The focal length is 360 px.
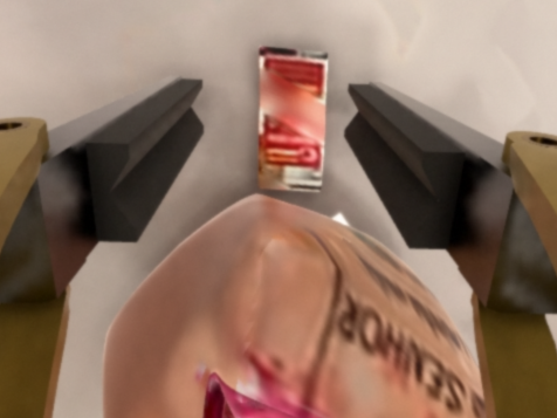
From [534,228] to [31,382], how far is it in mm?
69

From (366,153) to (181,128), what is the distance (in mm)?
57

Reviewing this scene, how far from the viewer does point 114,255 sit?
6.64 inches

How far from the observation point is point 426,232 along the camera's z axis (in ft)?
0.234

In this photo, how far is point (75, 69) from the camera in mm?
143

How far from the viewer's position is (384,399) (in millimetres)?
88

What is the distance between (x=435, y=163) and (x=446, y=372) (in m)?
0.057

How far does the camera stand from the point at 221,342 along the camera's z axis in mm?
92

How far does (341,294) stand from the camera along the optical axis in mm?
90

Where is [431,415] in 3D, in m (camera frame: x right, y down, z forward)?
(0.033, 0.040, 0.091)

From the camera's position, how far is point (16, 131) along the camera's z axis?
0.048m

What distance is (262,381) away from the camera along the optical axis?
0.278 ft

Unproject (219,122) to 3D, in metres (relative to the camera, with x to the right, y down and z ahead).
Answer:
(-0.026, -0.041, 0.151)

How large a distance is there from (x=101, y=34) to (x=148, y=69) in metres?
0.025

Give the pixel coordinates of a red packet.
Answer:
(291,111)
